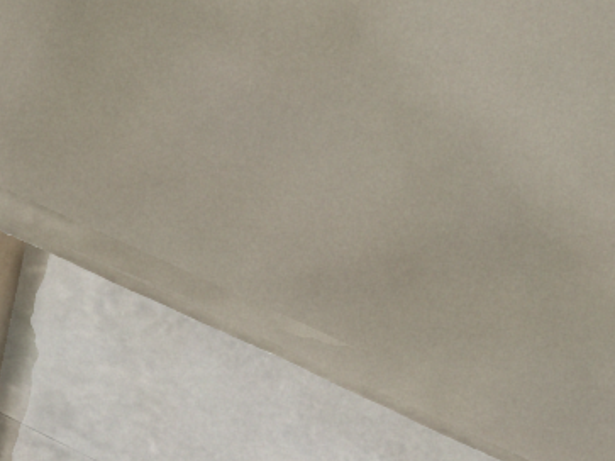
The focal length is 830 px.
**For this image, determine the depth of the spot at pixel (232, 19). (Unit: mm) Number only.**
153

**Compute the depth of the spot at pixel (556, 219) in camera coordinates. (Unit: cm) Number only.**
13.8

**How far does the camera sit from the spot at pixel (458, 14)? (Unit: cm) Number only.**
15.0

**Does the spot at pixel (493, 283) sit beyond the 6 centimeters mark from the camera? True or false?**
true

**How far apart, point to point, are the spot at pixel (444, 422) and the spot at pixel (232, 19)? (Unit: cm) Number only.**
8.1

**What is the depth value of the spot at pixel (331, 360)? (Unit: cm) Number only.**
13.3

